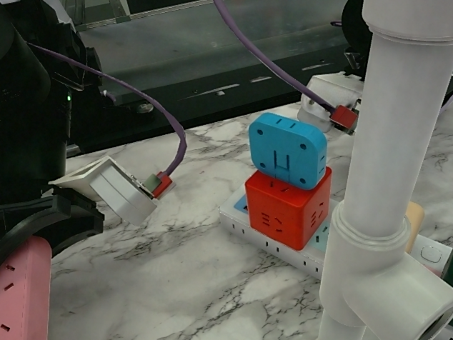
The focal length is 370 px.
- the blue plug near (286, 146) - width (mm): 67
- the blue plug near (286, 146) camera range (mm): 292
